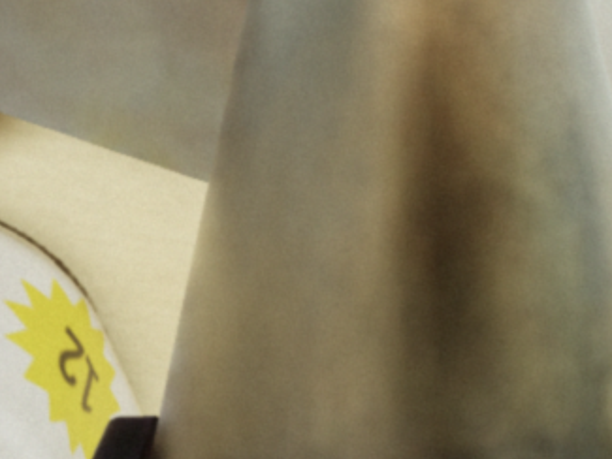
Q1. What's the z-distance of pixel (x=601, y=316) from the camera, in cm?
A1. 15.2 cm

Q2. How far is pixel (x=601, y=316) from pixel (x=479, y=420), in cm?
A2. 2.9 cm

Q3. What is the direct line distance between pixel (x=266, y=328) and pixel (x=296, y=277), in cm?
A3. 0.8 cm

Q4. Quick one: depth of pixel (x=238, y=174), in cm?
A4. 18.7 cm

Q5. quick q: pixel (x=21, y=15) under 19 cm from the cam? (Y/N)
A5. N

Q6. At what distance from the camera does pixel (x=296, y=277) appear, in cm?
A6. 15.6 cm

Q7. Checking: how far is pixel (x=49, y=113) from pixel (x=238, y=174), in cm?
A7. 21.9 cm

